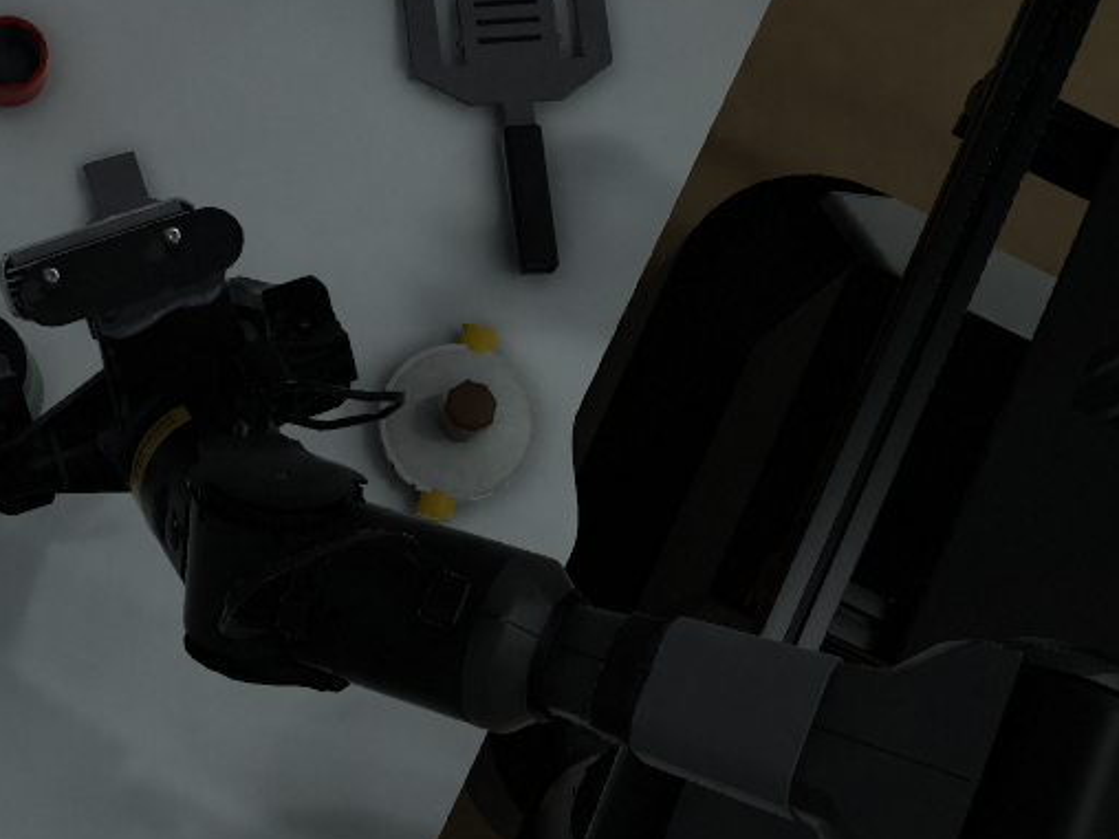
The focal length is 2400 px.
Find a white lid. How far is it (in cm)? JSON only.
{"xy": [468, 386], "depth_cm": 103.8}
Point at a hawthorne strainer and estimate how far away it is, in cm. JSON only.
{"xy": [507, 73], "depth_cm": 110.7}
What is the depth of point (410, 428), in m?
1.064
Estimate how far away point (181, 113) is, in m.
1.096
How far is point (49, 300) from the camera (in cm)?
83.1
